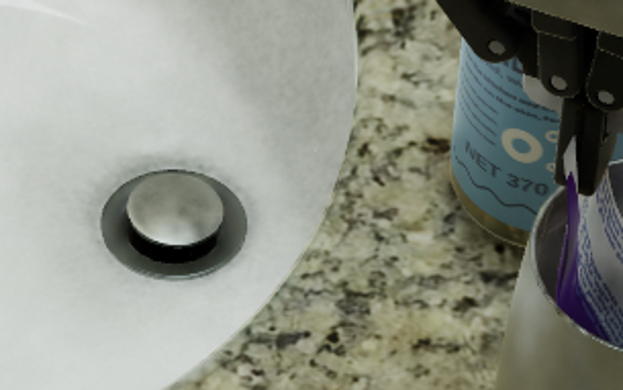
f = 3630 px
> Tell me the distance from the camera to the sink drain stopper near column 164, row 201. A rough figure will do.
1.4 m
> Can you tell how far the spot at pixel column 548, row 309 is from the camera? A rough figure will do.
1.0 m
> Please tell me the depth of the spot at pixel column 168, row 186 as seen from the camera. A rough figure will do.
1.4 m
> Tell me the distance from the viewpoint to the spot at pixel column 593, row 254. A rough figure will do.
1.0 m
